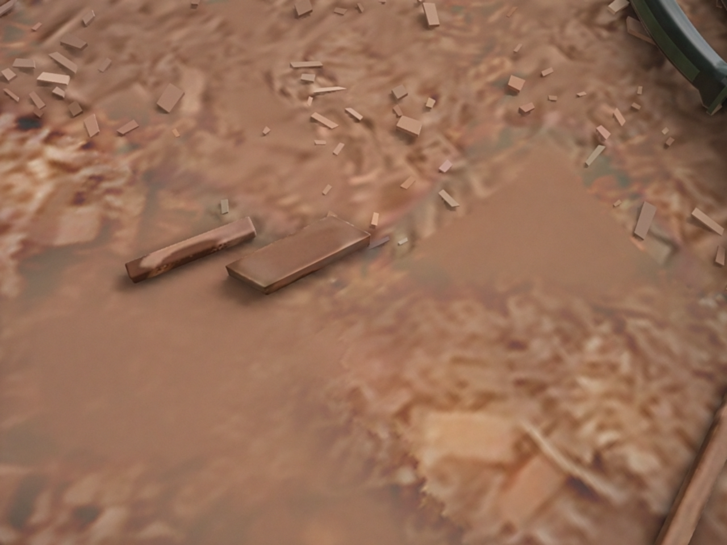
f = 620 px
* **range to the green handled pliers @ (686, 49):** 10.3 inches.
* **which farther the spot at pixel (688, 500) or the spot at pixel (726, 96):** The spot at pixel (726, 96).
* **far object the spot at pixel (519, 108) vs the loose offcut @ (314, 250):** The spot at pixel (519, 108).
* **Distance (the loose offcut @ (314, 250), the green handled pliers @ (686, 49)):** 7.1 inches.
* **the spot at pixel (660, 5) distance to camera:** 10.7 inches.
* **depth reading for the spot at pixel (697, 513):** 7.7 inches.
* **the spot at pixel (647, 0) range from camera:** 10.9 inches.
